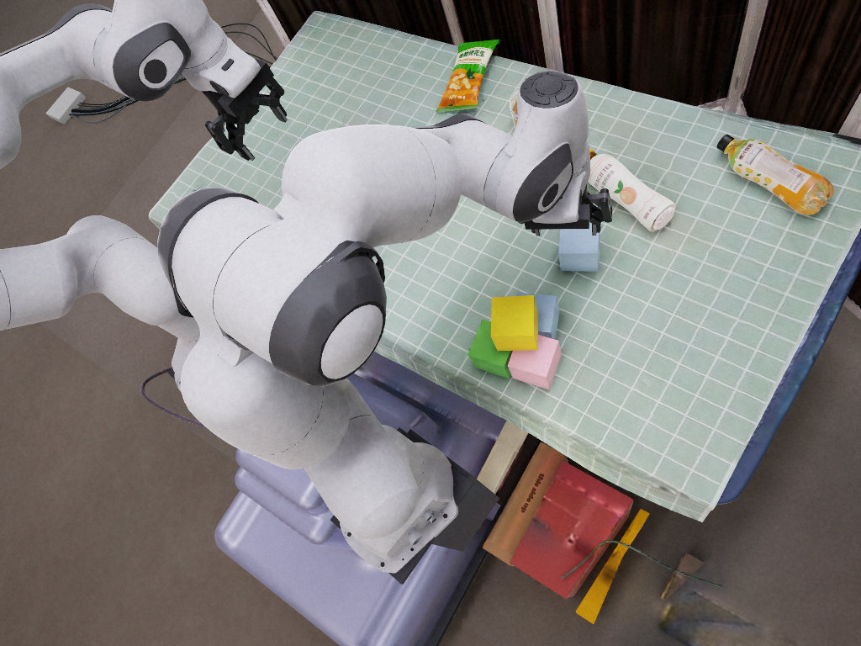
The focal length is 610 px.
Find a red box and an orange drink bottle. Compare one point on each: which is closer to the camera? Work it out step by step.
Red box: at (559, 529), depth ~ 133.1 cm
Orange drink bottle: at (802, 184), depth ~ 104.6 cm
Comparison: 104.6 < 133.1
Answer: orange drink bottle
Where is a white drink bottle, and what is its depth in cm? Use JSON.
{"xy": [630, 193], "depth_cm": 113.4}
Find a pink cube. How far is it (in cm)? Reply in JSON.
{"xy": [543, 373], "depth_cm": 103.0}
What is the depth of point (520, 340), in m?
1.011
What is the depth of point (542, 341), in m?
1.052
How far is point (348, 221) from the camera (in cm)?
49.4
